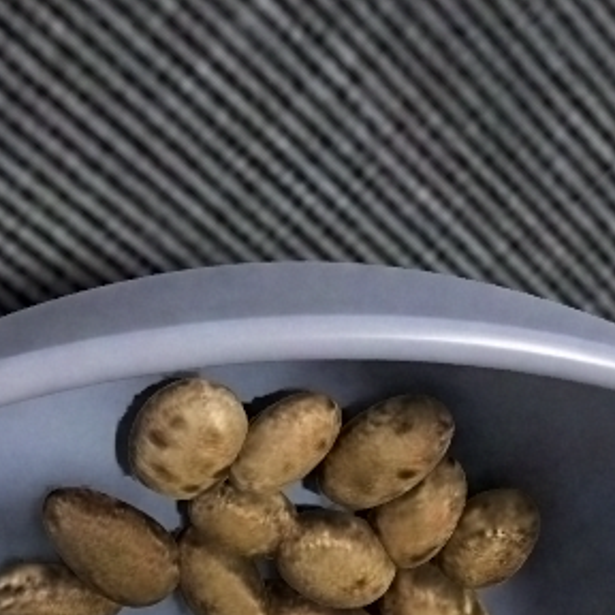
- Report the point-to-point distance between pixel x=300, y=349 and pixel x=370, y=131.
A: 2.2 centimetres B: 4.1 centimetres C: 7.6 centimetres
- C
- pixel x=398, y=549 further than 20 centimetres from cam
A: No B: Yes
- A
- Give an estimate of the distance between pixel x=398, y=549 and pixel x=69, y=208.
A: 14.9 centimetres B: 32.3 centimetres C: 6.9 centimetres
- C
- From the camera, how far is pixel x=300, y=349?
A: 3.2 centimetres B: 5.3 centimetres
- B
- how far away is pixel x=69, y=208 from the camera in this shot
A: 12.4 centimetres B: 6.3 centimetres C: 3.2 centimetres
- A
- How far is it from pixel x=577, y=396 over to pixel x=590, y=24?
A: 1.1 centimetres B: 11.5 centimetres C: 5.3 centimetres D: 2.4 centimetres
- C
- Tell me how far into the scene pixel x=370, y=131 sits, measured from the camera.
A: 24.1 centimetres B: 12.3 centimetres C: 92.8 centimetres D: 47.3 centimetres
- B
